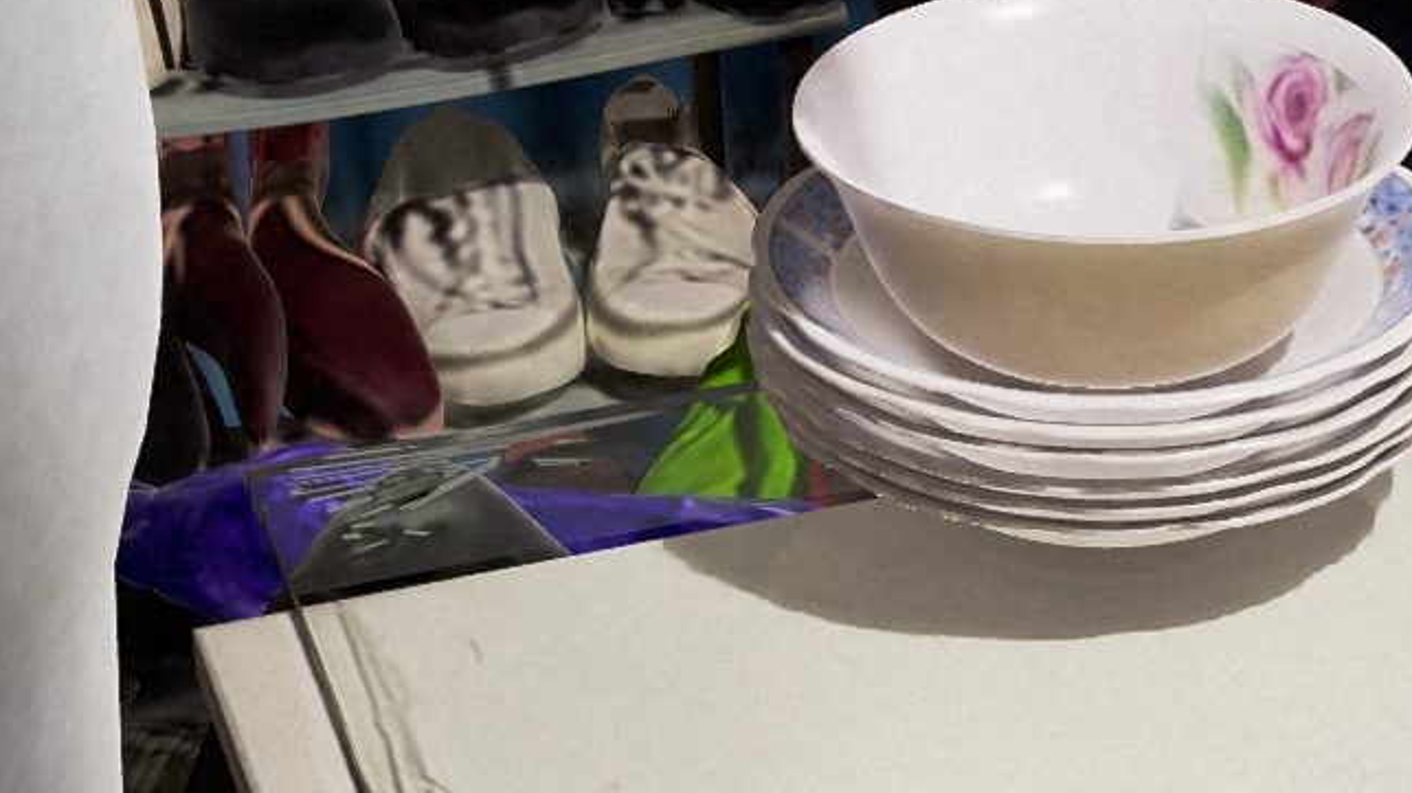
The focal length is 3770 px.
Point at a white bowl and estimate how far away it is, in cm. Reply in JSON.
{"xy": [1145, 154], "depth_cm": 119.4}
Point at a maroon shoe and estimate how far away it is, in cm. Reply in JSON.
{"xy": [383, 387], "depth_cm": 184.4}
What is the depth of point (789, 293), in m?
1.11
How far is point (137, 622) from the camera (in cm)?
196.6
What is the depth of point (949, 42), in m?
1.18
